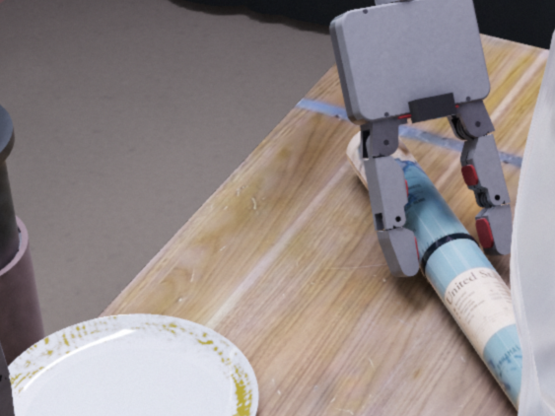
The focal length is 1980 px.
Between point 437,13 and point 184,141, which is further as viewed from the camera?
point 184,141

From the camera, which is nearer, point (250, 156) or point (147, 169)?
point (250, 156)

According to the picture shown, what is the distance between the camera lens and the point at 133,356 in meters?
1.96

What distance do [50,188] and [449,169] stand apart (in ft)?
5.30

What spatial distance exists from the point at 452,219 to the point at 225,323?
0.26 meters

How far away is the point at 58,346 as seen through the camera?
77.42 inches

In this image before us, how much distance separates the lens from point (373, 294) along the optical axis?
201.8 cm

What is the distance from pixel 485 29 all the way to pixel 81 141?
80.8 cm

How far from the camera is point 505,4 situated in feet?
12.32

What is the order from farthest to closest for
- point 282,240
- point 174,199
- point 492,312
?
point 174,199 > point 282,240 > point 492,312

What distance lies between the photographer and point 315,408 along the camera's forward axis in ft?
6.19

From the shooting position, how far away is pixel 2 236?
212.3 cm

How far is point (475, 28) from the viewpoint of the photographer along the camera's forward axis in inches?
79.01

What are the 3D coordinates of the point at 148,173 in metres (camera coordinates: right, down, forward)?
(-0.242, -0.066, 3.699)

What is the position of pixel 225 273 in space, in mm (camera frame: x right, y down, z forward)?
(-54, 68, 2059)

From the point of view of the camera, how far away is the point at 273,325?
78.25 inches

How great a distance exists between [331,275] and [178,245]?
0.17 metres

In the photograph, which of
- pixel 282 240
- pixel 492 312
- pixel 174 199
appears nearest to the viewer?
pixel 492 312

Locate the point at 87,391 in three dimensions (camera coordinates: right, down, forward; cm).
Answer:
(-18.5, 17.9, 192.2)

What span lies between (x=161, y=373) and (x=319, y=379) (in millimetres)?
156

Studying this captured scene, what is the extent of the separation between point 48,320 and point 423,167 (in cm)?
132.8

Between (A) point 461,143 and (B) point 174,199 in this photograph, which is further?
(B) point 174,199

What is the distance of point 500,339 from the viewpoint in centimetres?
186.6
